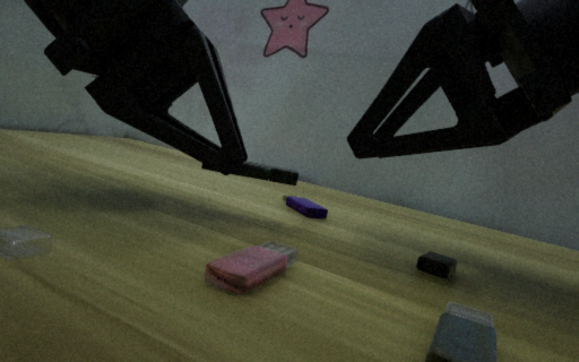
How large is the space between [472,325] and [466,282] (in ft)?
0.267

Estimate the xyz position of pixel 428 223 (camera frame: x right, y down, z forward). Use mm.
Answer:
(123, 38, 370)

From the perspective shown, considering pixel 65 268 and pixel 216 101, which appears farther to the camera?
pixel 216 101

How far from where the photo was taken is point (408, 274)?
0.213 m

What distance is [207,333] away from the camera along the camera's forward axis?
0.402 ft

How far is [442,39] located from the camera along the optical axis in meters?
0.198

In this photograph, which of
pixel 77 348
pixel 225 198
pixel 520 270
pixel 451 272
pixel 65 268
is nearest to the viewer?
pixel 77 348

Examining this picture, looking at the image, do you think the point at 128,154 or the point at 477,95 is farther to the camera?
the point at 128,154

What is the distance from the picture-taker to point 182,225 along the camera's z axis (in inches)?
8.98

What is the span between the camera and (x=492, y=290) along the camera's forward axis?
0.211 metres

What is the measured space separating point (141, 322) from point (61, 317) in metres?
0.022

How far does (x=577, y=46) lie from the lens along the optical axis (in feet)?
0.623

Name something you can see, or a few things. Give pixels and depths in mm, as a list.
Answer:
- pink usb drive (260, 265): 164 mm
- clear cap (14, 243): 146 mm
- black usb drive (256, 167): 249 mm
- purple usb drive (311, 207): 304 mm

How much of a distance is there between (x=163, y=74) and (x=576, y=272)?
296 mm

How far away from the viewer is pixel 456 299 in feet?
0.619

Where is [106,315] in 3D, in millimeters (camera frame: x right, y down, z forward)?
(-54, 40, 123)

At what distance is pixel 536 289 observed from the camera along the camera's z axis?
0.227 meters

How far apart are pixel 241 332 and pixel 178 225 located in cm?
11.2
